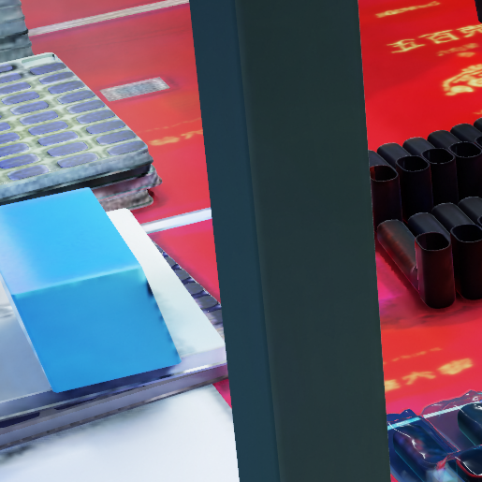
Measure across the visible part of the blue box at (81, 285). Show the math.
True size ≈ 8.7 cm
Opposite edges: (15, 314), (138, 262)
Apparent size = √((138 - 15)² + (314 - 262)²) = 134 px
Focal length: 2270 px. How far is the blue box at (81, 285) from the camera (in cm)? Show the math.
Depth = focal length · true size / apparent size = 2270 · 8.7 / 134 = 147.4 cm
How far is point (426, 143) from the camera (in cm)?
188.9
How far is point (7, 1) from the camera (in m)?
2.03
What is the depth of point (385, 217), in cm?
176.5
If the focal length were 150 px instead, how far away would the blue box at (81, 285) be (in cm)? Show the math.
Depth = focal length · true size / apparent size = 150 · 8.7 / 134 = 9.7 cm
